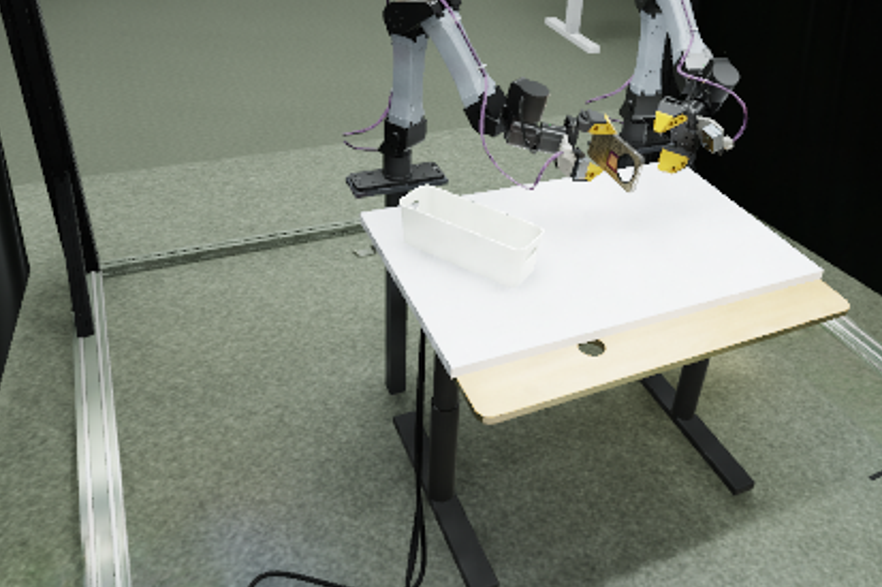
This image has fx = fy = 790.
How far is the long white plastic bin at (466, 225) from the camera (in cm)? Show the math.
Physical span ≈ 27.3 cm
Edge pixels: (401, 207), (535, 261)
Apparent span = √((535 − 401)² + (261 − 207)²) = 144 px
Distance = focal length × physical span ÷ apparent span = 790 × 27.3 ÷ 144 = 149.8 cm
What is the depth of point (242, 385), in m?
2.043
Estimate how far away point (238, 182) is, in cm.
292.8
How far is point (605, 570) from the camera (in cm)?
166.6
